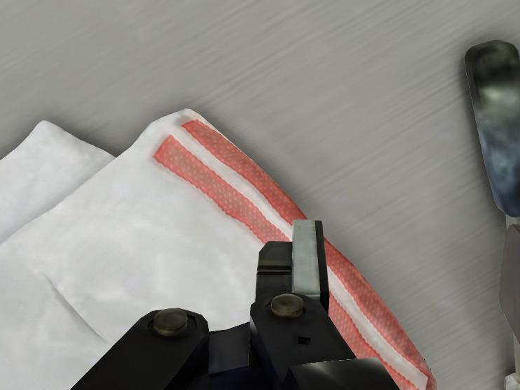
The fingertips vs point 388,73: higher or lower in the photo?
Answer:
lower
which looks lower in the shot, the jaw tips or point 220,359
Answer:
point 220,359
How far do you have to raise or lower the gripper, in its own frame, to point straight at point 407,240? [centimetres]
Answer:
6.2 down
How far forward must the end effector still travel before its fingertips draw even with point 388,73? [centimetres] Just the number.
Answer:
13.7
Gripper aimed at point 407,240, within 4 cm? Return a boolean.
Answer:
false
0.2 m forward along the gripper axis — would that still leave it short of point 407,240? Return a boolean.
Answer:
false
